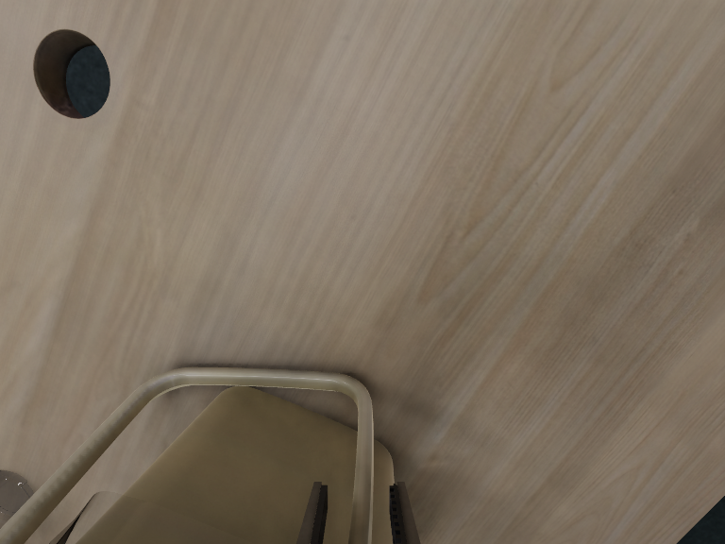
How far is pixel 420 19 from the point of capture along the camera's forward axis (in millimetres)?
185

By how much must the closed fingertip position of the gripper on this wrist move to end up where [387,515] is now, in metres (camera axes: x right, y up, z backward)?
(0.016, -0.034, -0.034)

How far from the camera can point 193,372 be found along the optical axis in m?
0.232

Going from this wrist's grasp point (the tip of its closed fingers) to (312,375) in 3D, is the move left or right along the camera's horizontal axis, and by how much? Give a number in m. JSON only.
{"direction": "left", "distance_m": 0.032}

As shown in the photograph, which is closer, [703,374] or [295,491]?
[295,491]

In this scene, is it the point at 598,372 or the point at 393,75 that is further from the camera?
the point at 598,372

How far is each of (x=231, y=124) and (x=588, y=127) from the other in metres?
0.211

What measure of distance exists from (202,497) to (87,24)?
0.895 feet

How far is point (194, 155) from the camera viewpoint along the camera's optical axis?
0.211 meters

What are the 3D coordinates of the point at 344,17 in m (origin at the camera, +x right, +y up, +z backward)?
(-0.010, 0.144, -0.188)

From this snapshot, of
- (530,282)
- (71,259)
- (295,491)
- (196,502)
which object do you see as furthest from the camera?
(71,259)

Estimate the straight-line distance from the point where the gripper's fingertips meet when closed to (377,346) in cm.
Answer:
9.1

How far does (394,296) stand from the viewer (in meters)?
0.220

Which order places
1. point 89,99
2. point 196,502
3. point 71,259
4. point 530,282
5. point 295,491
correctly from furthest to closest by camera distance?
point 89,99, point 71,259, point 530,282, point 295,491, point 196,502

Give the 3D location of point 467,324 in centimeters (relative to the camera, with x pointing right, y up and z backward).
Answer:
(7.0, -3.5, -22.1)

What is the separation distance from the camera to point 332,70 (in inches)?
7.64

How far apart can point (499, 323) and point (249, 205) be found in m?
0.181

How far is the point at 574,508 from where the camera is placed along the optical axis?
244mm

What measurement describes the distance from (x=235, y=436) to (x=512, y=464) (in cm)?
19.3

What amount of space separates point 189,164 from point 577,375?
290 mm

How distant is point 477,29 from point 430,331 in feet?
0.590

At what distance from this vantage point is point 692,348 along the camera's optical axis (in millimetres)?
212

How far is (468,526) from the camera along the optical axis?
10.03 inches

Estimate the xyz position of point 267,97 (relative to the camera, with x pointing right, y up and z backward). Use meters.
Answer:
(-0.057, 0.105, -0.200)

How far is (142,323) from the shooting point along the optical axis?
0.239 m

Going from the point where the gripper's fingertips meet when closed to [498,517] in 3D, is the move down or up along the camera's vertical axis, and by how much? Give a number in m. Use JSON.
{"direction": "down", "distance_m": 0.080}

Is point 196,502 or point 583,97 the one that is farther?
point 583,97
